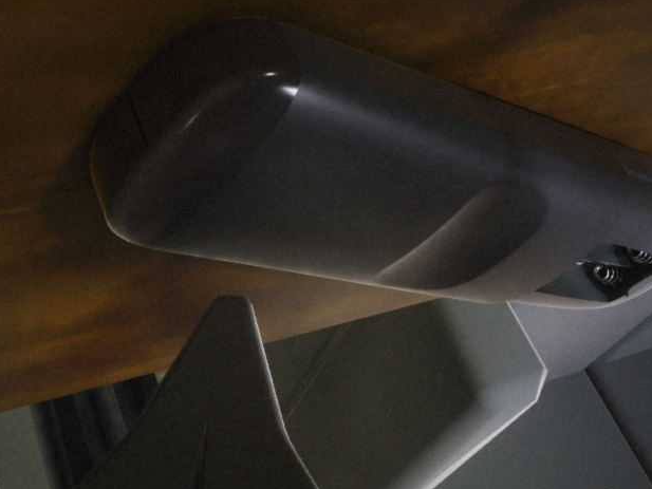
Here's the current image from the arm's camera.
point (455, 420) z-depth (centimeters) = 132
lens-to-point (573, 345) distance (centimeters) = 181
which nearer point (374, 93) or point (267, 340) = point (374, 93)
